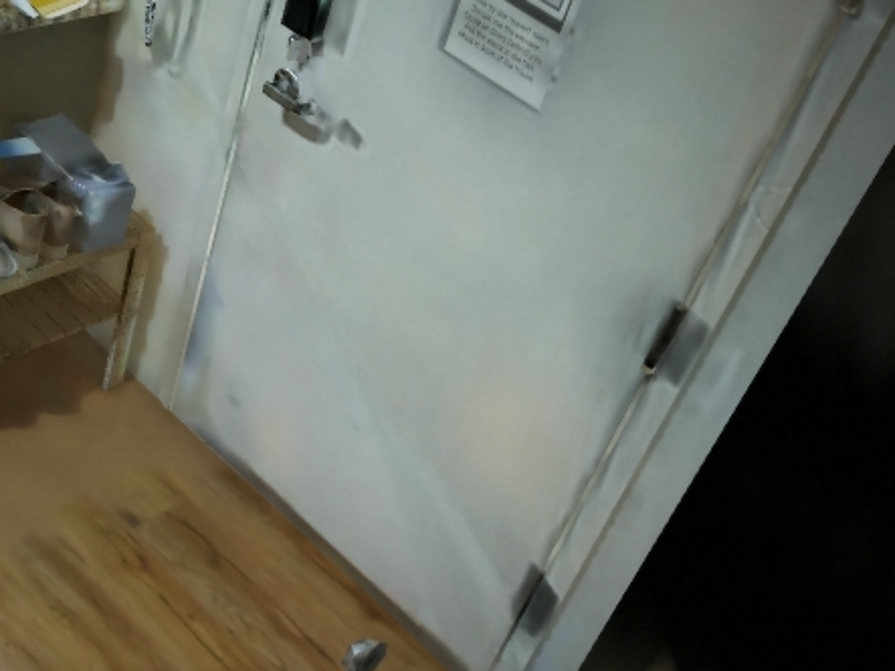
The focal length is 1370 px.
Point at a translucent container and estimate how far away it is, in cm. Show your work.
Location: (110, 193)
Edge pixels: (22, 123), (125, 236)
Apparent size = √((125 − 22)² + (236 − 123)²) = 153 px
Real size ≈ 30.6 cm
Depth = focal length × real size ÷ apparent size = 1370 × 30.6 ÷ 153 = 274.0 cm
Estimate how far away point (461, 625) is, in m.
2.629
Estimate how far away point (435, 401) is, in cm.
248.4
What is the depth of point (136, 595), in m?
2.674
